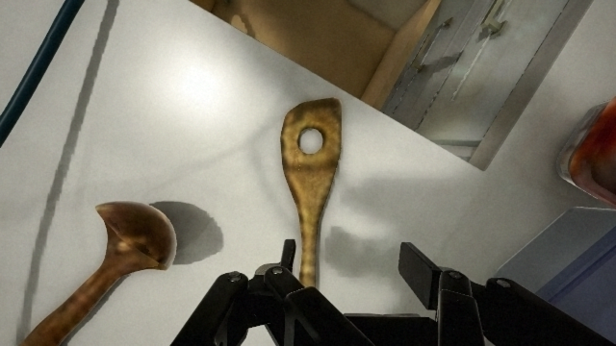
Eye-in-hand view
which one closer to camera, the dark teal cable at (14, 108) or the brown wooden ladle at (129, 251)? The dark teal cable.
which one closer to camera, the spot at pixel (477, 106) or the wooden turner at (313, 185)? The wooden turner at (313, 185).
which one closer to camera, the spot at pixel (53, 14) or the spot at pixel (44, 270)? The spot at pixel (53, 14).
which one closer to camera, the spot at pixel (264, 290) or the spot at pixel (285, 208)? The spot at pixel (264, 290).
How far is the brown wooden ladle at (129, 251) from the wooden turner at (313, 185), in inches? 7.7 in.
